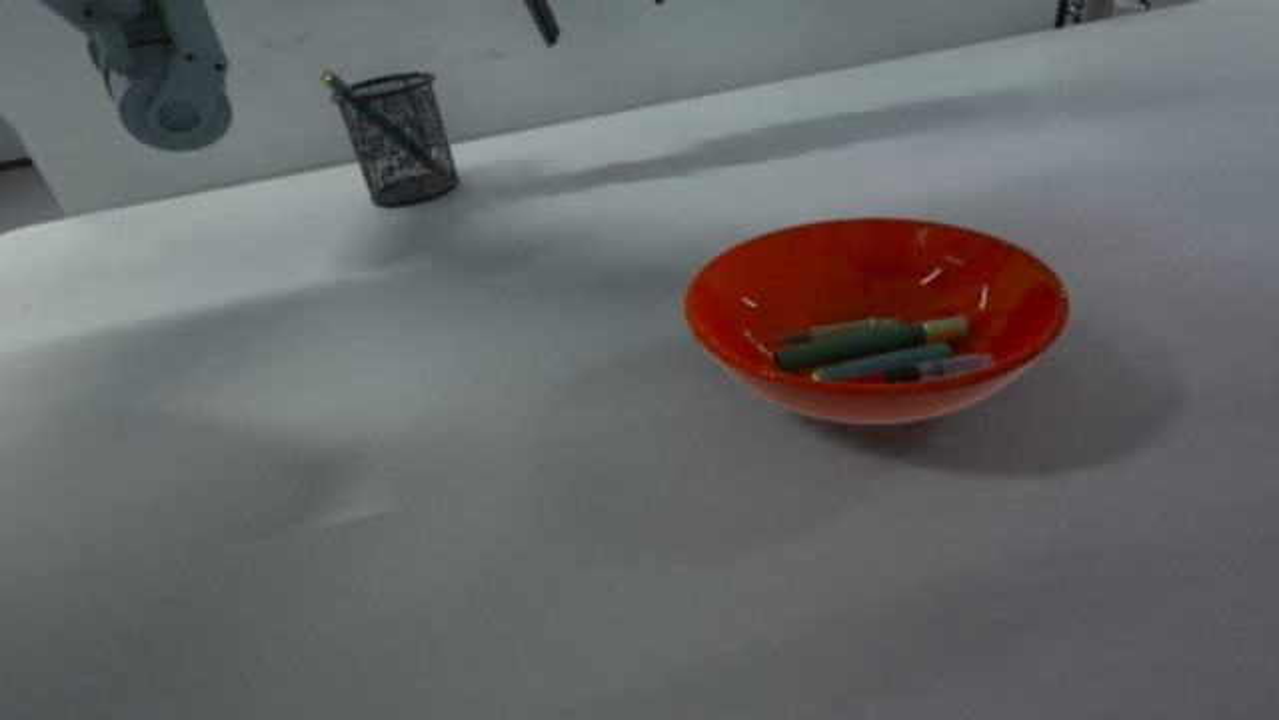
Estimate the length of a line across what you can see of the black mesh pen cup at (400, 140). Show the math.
Physical size ≈ 8.2 cm
Endpoints: (353, 151), (445, 130)
Size in pixels = √((445 - 353)² + (151 - 130)²) = 94 px
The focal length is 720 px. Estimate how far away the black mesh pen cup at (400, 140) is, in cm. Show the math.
Distance from the camera = focal length · physical size / size in pixels = 720 · 8.2 / 94 = 62.8 cm
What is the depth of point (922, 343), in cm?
31.7
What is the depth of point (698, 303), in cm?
32.8
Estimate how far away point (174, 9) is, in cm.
46.2
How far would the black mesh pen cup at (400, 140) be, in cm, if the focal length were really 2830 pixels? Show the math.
Distance from the camera = focal length · physical size / size in pixels = 2830 · 8.2 / 94 = 246.9 cm
